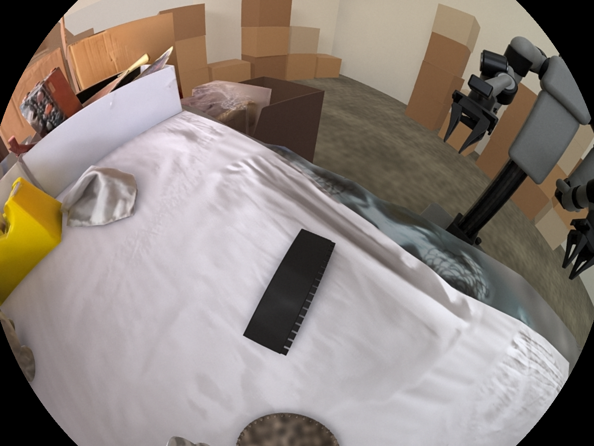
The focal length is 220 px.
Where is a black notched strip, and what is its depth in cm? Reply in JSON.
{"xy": [273, 330], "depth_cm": 13.5}
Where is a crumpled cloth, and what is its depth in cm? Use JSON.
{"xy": [97, 186], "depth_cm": 17.5}
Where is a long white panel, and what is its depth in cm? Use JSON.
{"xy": [142, 95], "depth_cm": 24.8}
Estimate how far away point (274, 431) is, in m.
0.09
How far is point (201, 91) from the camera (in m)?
0.46
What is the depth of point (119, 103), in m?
0.22
